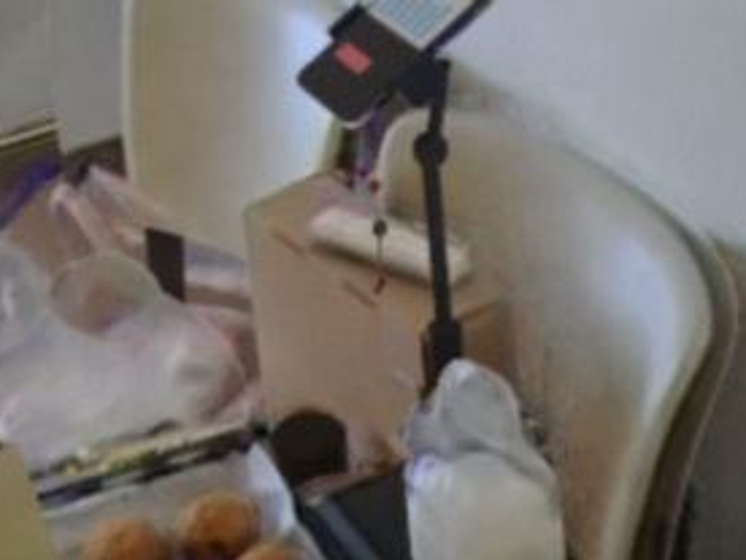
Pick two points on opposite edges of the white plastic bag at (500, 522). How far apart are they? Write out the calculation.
Actual size ≈ 9.0 cm
Endpoints: (411, 531), (561, 517)
Size in pixels = √((561 − 411)² + (531 − 517)²) = 151 px
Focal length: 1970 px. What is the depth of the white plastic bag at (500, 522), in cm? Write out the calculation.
Distance from the camera = focal length × actual size / size in pixels = 1970 × 9.0 / 151 = 117.4 cm
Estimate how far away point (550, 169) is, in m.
1.574
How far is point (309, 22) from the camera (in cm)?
185.9
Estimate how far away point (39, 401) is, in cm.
178.8
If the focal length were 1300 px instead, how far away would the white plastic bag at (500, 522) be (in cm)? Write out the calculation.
Distance from the camera = focal length × actual size / size in pixels = 1300 × 9.0 / 151 = 77.5 cm
